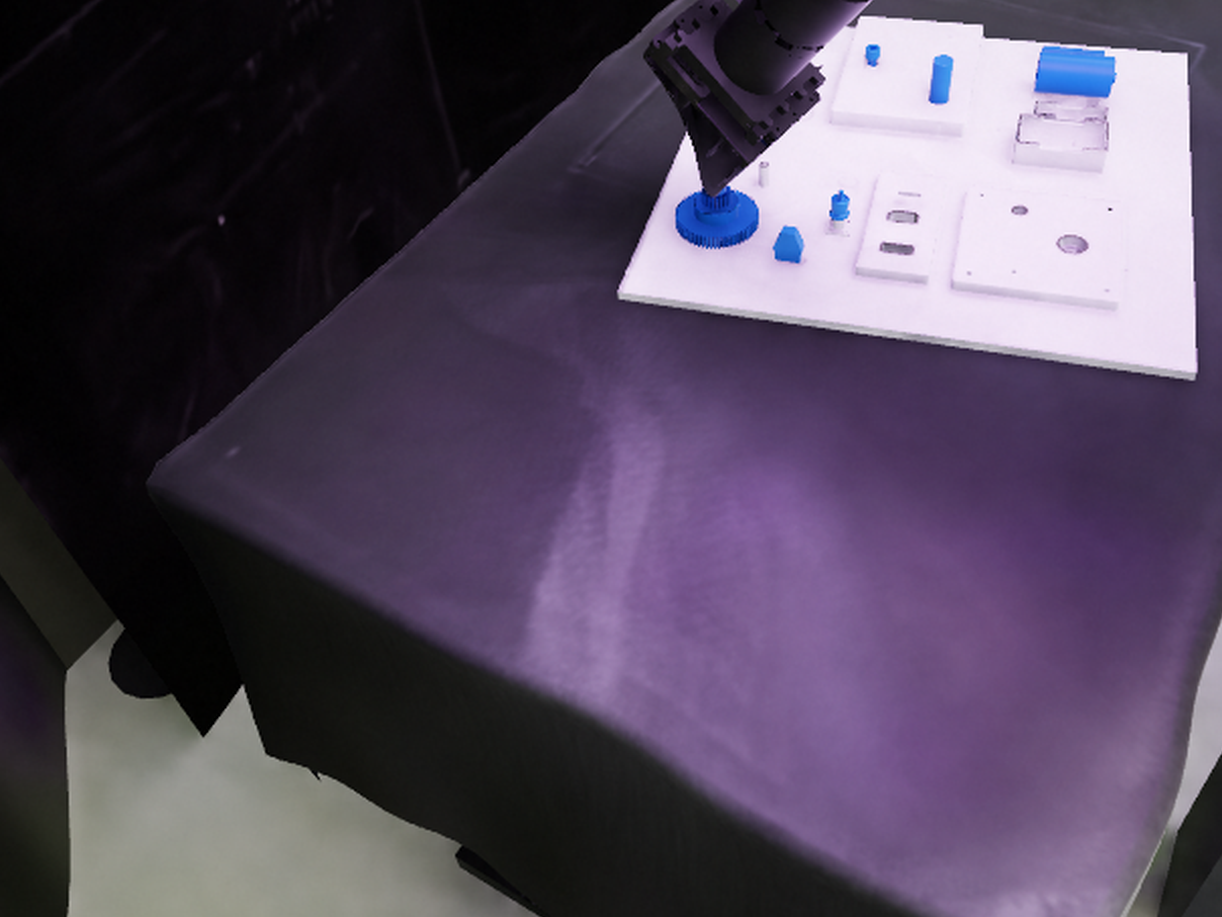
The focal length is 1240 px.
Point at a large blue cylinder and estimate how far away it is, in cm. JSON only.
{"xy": [1095, 81], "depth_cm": 98.0}
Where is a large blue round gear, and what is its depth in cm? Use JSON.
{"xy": [731, 227], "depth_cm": 90.5}
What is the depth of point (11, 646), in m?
1.42
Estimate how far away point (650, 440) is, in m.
0.79
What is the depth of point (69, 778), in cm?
148.4
